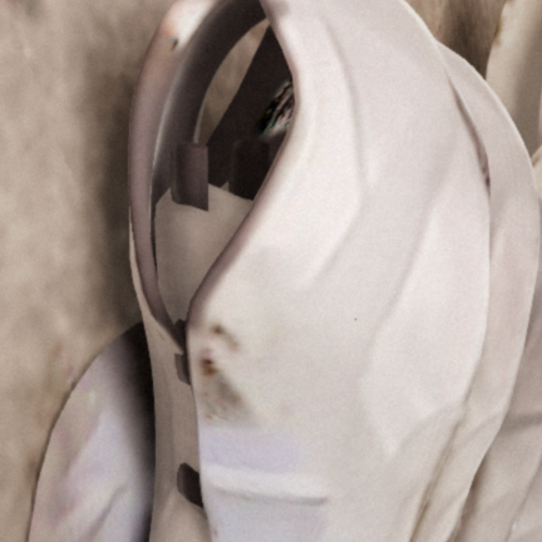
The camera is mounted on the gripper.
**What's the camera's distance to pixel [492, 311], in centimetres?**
28.9 cm.

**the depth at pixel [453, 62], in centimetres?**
31.6 cm from the camera.

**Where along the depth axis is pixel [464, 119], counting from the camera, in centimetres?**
It's roughly 27.7 cm from the lens.

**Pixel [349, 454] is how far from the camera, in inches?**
About 11.2 in from the camera.

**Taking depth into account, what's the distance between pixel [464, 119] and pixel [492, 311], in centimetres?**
Best guess: 5.5 cm.

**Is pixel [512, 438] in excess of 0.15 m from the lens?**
yes

